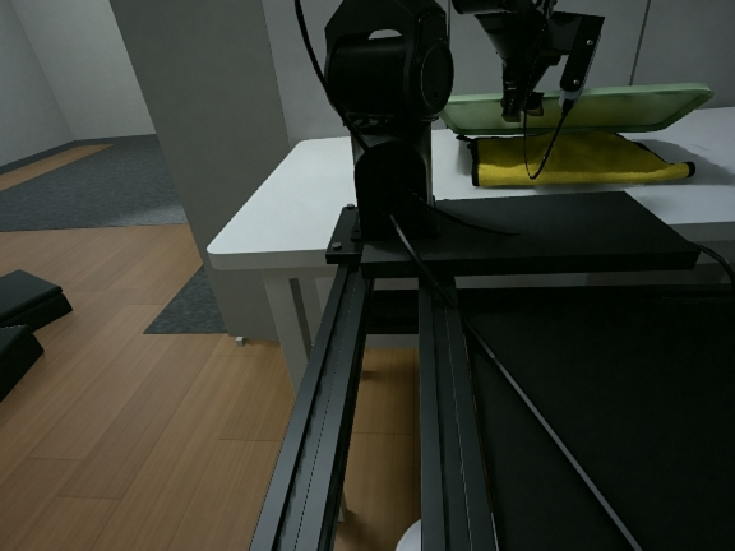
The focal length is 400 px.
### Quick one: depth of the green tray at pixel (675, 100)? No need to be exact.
58 cm

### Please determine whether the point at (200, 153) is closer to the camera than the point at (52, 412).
yes

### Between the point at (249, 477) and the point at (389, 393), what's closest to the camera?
the point at (249, 477)

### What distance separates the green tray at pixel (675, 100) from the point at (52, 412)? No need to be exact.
179 cm

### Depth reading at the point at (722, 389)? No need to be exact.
24 cm

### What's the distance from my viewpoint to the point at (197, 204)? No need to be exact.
123 cm

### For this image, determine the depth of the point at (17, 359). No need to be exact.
145 cm

